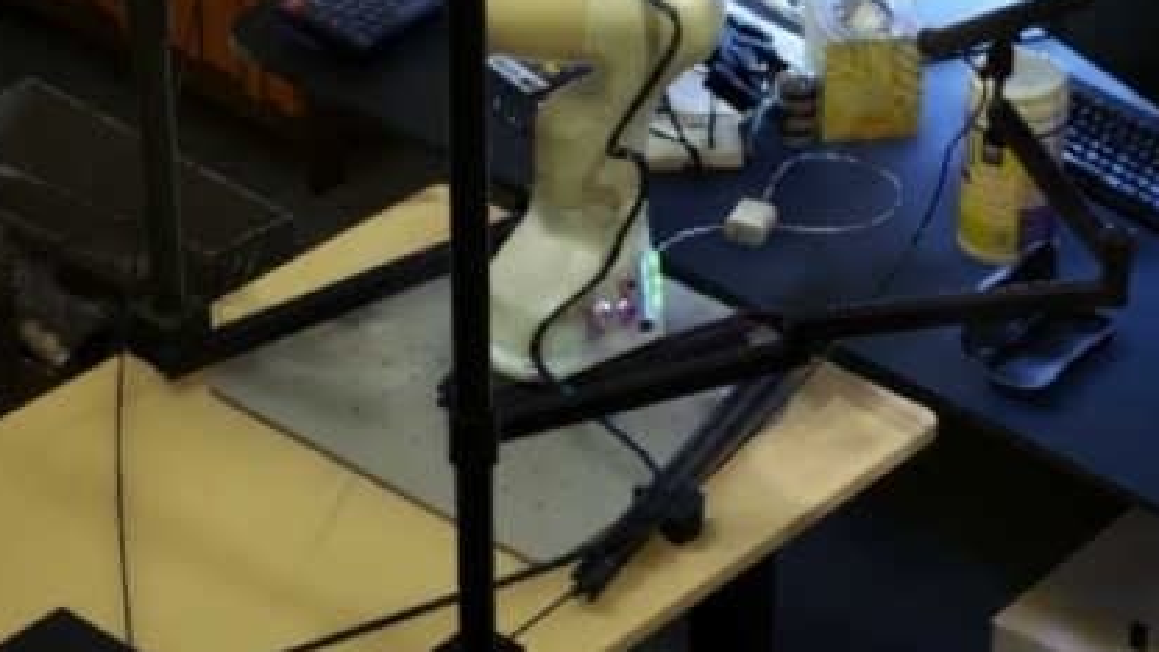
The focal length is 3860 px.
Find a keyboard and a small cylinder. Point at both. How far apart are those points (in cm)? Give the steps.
Keyboard: at (405, 4), depth ≈ 450.0 cm
Small cylinder: at (806, 82), depth ≈ 427.1 cm
Gap across the image ≈ 47.5 cm
Depth gap = 450.0 - 427.1 = 22.9 cm
Total distance = √(gap across the image² + depth gap²) = √(47.5² + 22.9²) = 52.7 cm
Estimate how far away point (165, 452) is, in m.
3.72
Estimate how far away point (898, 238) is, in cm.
414.7
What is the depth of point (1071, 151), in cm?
424.5
